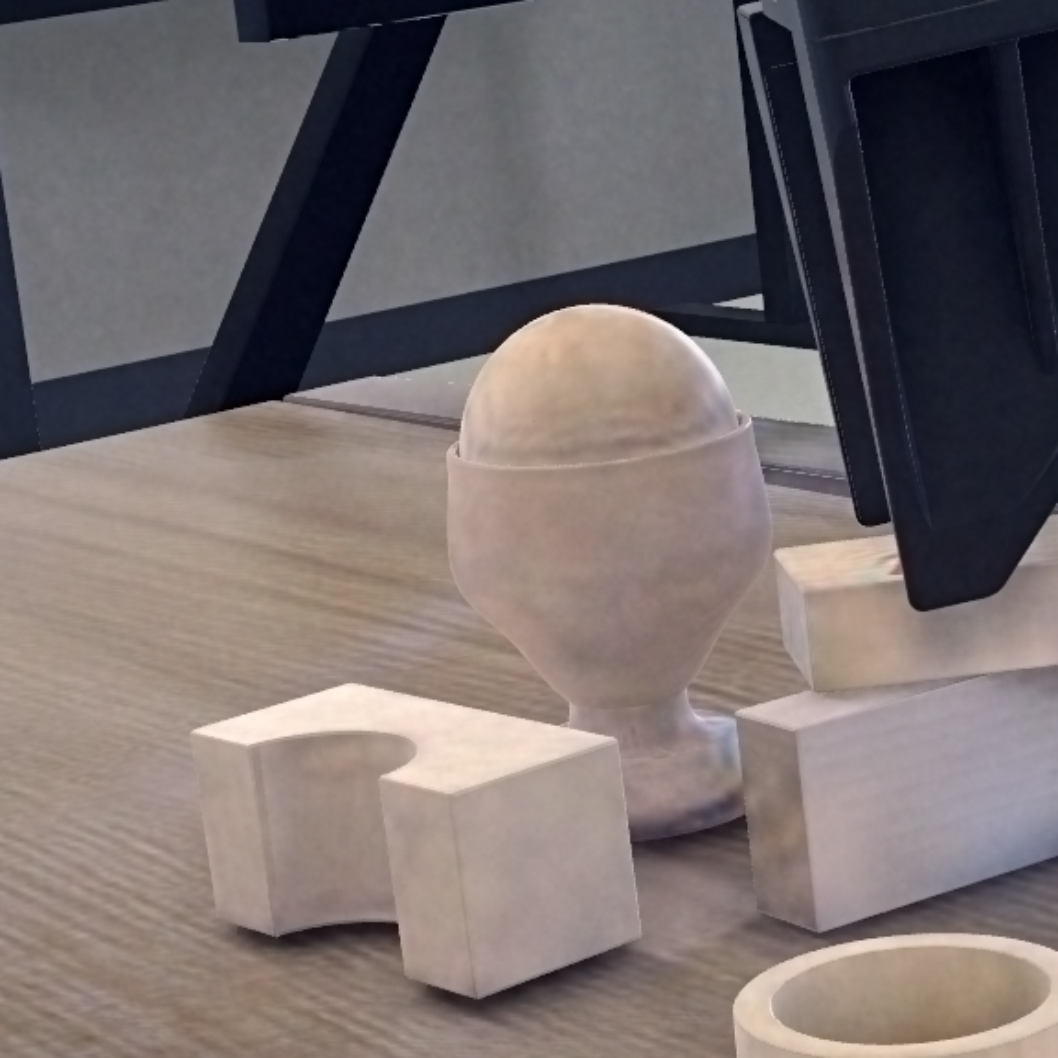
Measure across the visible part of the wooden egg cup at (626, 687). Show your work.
True size ≈ 5.9 cm
Endpoints: (601, 462), (644, 841)
Size in pixels = √((644 − 601)² + (841 − 462)²) = 381 px
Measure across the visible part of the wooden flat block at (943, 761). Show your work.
True size ≈ 3.0 cm
Endpoints: (934, 679), (957, 888)
Size in pixels = √((957 − 934)² + (888 − 679)²) = 210 px
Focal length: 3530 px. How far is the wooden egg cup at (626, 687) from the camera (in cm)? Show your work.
Distance from the camera = focal length × true size / size in pixels = 3530 × 5.9 / 381 = 54.7 cm
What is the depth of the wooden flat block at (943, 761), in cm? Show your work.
Distance from the camera = focal length × true size / size in pixels = 3530 × 3.0 / 210 = 50.4 cm
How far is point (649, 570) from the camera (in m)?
0.520
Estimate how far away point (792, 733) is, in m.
0.478
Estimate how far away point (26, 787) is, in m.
0.605
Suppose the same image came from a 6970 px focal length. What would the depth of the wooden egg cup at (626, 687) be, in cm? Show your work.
Distance from the camera = focal length × true size / size in pixels = 6970 × 5.9 / 381 = 107.9 cm
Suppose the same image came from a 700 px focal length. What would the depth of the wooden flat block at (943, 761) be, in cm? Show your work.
Distance from the camera = focal length × true size / size in pixels = 700 × 3.0 / 210 = 10.0 cm
